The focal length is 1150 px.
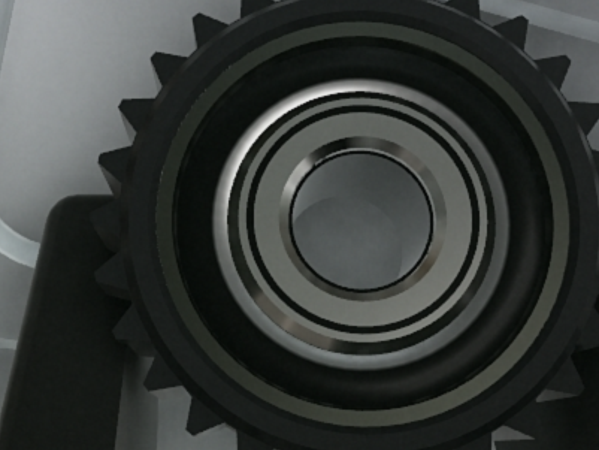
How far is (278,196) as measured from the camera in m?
0.061

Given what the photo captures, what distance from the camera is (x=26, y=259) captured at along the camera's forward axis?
104 millimetres

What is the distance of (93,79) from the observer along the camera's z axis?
3.94 inches

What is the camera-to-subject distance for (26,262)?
0.103m

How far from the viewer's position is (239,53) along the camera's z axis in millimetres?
62

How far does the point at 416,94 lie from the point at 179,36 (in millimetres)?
41

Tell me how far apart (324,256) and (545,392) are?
47mm

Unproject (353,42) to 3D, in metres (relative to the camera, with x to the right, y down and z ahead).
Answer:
(0.003, -0.010, 0.063)

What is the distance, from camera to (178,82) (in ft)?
0.200

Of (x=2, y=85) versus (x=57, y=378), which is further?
(x=2, y=85)

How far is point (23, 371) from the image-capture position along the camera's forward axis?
59mm

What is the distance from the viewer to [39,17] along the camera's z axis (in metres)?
0.098

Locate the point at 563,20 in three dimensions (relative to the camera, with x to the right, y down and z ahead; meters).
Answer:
(0.022, -0.017, 0.100)

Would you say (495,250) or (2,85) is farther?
(2,85)
